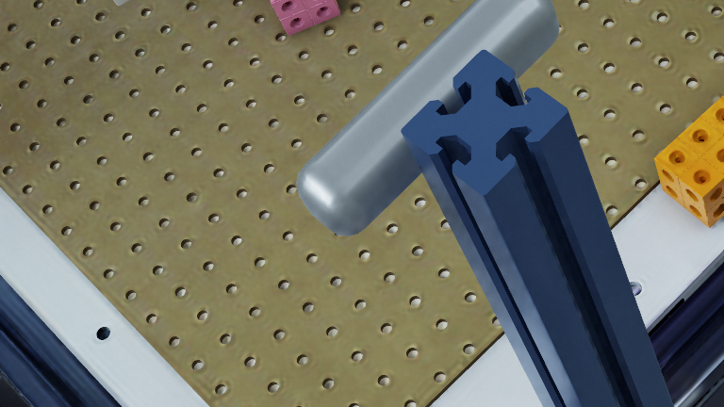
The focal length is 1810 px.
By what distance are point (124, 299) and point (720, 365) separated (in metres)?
0.395

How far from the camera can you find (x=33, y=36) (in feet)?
4.422

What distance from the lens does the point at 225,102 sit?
1.269 m

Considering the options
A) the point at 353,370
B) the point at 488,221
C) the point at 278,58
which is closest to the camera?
the point at 488,221

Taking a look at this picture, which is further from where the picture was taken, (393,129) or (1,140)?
(1,140)

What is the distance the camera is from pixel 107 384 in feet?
3.893

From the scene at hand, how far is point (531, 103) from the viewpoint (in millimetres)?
658

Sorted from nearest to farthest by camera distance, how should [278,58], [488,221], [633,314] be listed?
[488,221]
[633,314]
[278,58]

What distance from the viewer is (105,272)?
1.227 meters

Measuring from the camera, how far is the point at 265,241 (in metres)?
1.203

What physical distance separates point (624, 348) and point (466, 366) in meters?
0.320

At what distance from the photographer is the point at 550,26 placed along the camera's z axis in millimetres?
700

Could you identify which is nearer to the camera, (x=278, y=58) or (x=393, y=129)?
(x=393, y=129)

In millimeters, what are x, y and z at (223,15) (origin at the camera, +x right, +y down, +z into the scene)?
(-100, -136, 1308)

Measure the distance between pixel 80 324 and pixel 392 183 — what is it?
22.59 inches

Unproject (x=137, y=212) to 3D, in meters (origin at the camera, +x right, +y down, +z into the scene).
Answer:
(-0.154, 0.006, 1.243)

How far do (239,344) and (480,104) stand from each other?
0.535m

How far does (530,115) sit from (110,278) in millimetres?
617

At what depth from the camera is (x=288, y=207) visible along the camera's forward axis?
3.973ft

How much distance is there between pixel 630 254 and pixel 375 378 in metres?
0.176

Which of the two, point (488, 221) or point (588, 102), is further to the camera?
point (588, 102)

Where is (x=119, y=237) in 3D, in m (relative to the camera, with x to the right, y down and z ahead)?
(-0.165, 0.023, 1.237)

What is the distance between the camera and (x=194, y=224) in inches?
48.23
